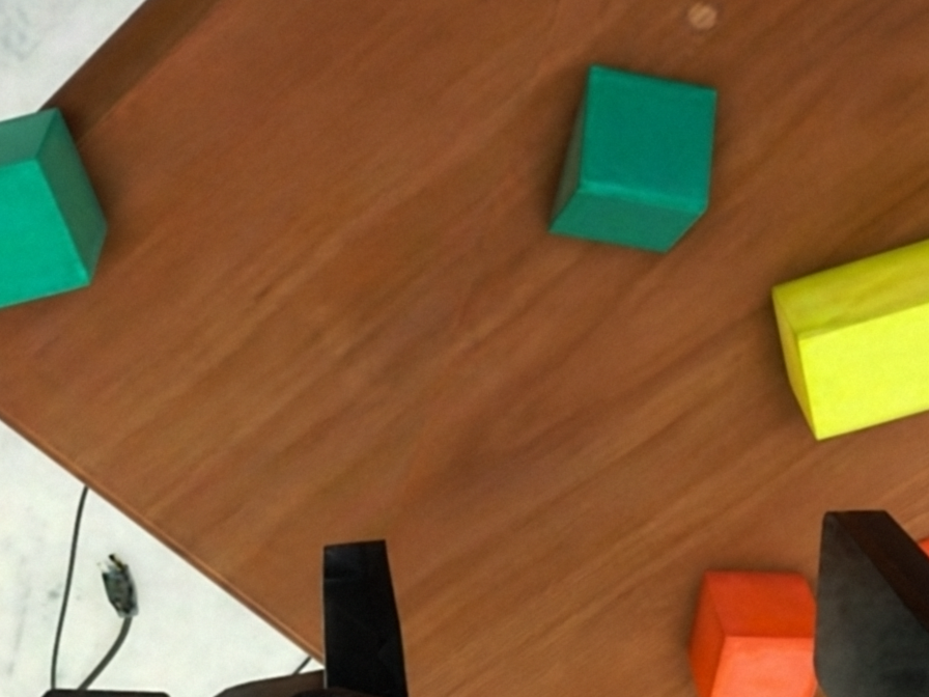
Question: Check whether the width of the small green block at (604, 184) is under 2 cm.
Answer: no

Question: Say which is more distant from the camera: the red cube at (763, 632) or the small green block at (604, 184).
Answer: the red cube

